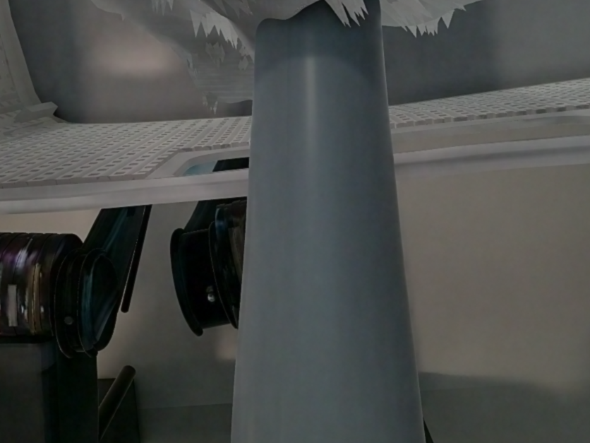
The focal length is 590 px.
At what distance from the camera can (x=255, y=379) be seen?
0.235ft

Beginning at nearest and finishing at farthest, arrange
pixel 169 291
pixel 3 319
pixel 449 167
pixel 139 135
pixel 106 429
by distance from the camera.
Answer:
pixel 449 167 → pixel 139 135 → pixel 3 319 → pixel 106 429 → pixel 169 291

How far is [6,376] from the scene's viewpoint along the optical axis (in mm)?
463

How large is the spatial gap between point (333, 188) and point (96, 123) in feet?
0.597

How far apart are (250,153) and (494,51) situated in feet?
0.577

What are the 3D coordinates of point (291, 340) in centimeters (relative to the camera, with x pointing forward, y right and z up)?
(7.0, 0.0, -1.4)

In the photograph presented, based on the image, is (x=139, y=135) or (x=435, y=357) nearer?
(x=139, y=135)

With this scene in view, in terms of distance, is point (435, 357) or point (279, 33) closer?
point (279, 33)

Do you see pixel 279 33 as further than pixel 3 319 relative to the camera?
No

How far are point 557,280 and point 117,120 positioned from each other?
98.7 centimetres

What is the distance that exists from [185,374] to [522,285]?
63.0 cm

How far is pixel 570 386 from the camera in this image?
1.096m

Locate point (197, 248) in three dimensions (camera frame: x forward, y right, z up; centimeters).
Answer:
(50.3, -8.4, -2.3)

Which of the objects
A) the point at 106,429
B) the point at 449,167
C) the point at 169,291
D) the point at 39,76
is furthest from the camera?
the point at 169,291

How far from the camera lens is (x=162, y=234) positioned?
1.024 m

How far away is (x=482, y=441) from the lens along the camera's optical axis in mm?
1119

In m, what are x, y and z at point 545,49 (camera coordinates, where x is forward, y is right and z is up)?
(0.227, 0.095, 0.065)

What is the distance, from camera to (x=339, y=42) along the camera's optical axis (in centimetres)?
7.7

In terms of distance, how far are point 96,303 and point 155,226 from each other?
1.764 ft

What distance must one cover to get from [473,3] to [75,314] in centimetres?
38.8

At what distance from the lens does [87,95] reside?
22.8 centimetres

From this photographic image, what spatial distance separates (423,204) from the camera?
1018 mm

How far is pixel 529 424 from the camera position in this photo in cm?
111.2
